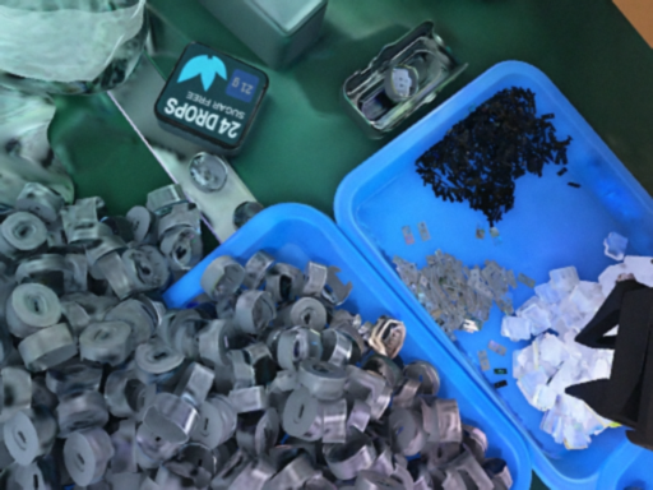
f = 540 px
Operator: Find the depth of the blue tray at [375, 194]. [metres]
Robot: 0.42
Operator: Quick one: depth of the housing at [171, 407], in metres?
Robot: 0.28
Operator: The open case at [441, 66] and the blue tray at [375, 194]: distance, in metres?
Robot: 0.13
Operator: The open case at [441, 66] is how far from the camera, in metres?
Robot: 0.45
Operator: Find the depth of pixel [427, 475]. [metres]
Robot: 0.33
